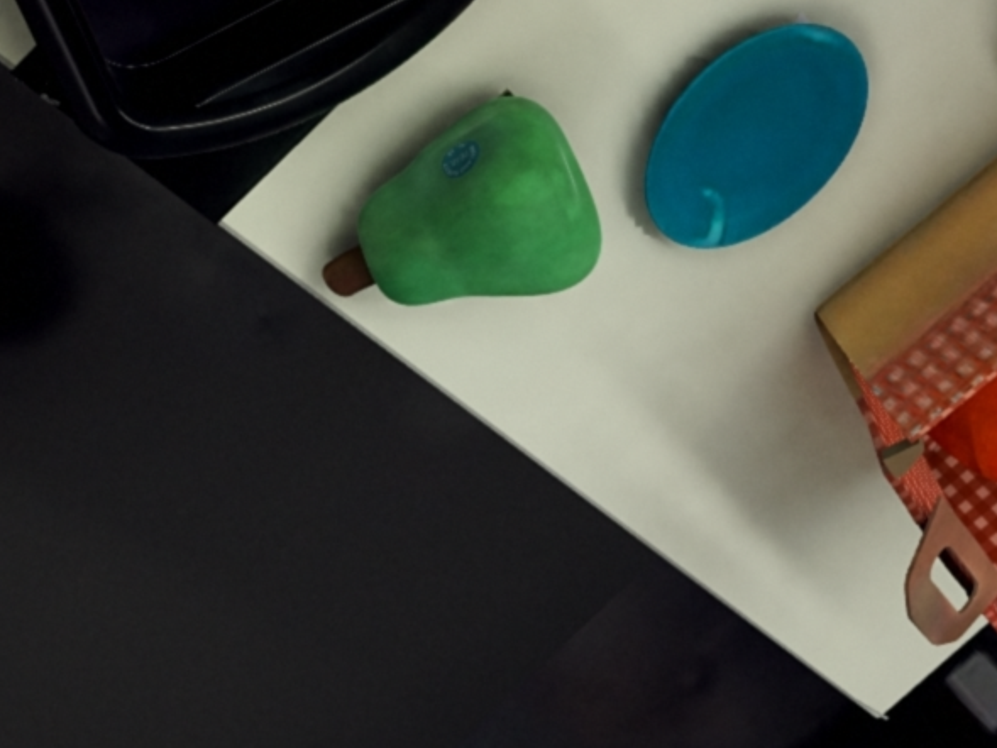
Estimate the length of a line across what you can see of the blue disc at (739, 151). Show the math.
Real size ≈ 9.9 cm
Edge pixels: (660, 231), (851, 40)
Size in pixels = sqrt((851 - 660)^2 + (231 - 40)^2) = 270 px
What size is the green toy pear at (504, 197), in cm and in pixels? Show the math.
Real size ≈ 7.9 cm
Edge pixels: (360, 209), (590, 190)
Size in pixels = sqrt((590 - 360)^2 + (209 - 190)^2) = 231 px
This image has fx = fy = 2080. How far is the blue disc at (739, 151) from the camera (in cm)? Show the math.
Depth = focal length * real size / size in pixels = 2080 * 9.9 / 270 = 76.3 cm
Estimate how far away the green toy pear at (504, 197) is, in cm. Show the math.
Depth = focal length * real size / size in pixels = 2080 * 7.9 / 231 = 71.1 cm
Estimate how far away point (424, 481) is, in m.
2.071
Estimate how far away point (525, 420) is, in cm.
85.4
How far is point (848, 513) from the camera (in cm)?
101.9
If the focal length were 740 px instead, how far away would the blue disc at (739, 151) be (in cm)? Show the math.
Depth = focal length * real size / size in pixels = 740 * 9.9 / 270 = 27.1 cm
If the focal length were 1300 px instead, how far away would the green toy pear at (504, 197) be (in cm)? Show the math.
Depth = focal length * real size / size in pixels = 1300 * 7.9 / 231 = 44.5 cm
